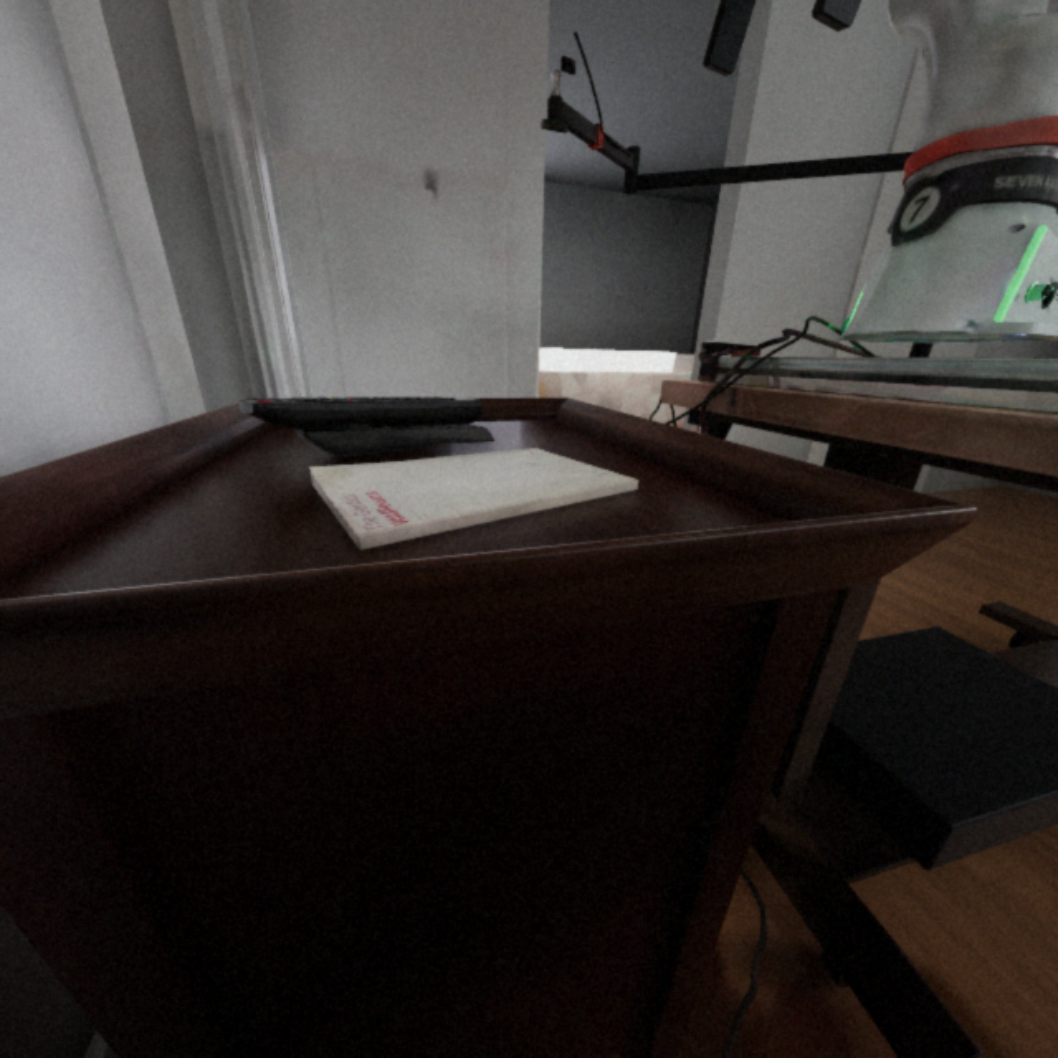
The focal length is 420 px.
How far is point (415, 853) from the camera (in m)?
0.225
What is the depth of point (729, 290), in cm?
177.9
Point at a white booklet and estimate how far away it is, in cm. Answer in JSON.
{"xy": [438, 505], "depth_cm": 23.4}
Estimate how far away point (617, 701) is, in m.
0.224
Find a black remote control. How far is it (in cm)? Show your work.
Location: (357, 412)
Edges: (247, 413), (481, 413)
Size in pixels = 481 - 247 = 234 px
Physical size ~ 20.0 cm
Depth = focal length * physical size / size in pixels = 420 * 20.0 / 234 = 35.9 cm
